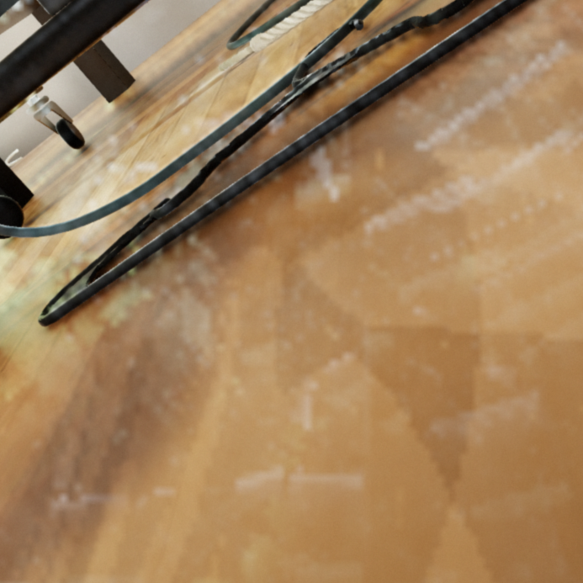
<question>Is the camera closer to the surface at <54, 156> than to the surface at <529, 193>?</question>
<answer>No.</answer>
<question>Camera-wise, the surface at <268, 145> or the surface at <257, 109>, which is closer?</question>
<answer>surface at <268, 145></answer>
<question>Could you estimate how far the surface at <35, 479> is from the camera, in cm? Leave out the unit.</question>
<answer>39.0</answer>
<question>What's the camera's distance to the surface at <548, 161>, in cm? Leave out the unit.</question>
<answer>29.7</answer>
<question>Could you check if the surface at <182, 473> is closer to the camera than 13 centimetres?</question>
<answer>No.</answer>
<question>I want to know how far the surface at <548, 161> is from the surface at <54, 156>. Report lengths in cm. Leave out the unit.</question>
<answer>138.9</answer>
<question>Between the surface at <268, 145> and the surface at <257, 109>, how far is it, in cm? Leave out the unit.</question>
<answer>12.4</answer>
